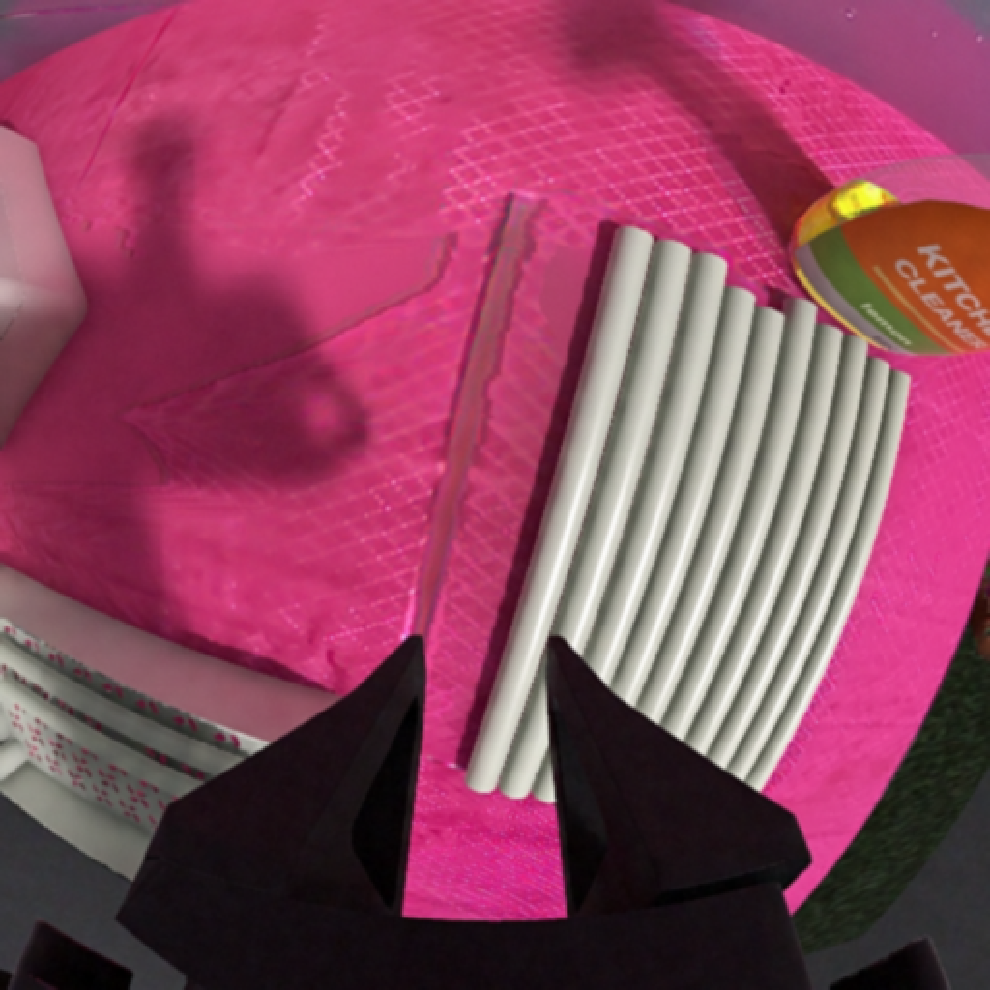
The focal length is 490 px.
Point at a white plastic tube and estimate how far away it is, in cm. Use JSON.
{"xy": [625, 260], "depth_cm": 18.4}
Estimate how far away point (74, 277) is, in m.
0.194
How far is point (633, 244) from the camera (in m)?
0.182
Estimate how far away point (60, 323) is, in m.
0.187
